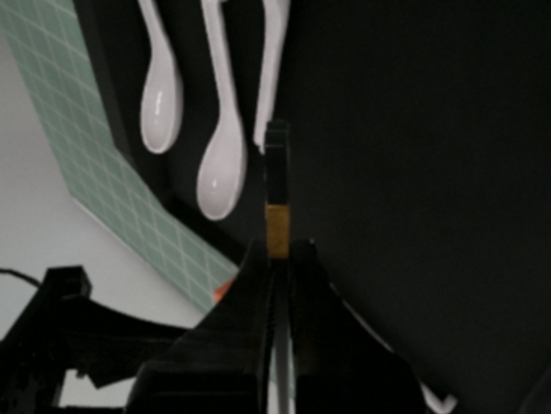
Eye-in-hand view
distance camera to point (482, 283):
0.253 meters
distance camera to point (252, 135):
0.340 meters
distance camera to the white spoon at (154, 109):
0.387 meters
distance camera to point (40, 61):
0.580 meters
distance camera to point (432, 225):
0.259 meters
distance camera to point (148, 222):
0.588 meters
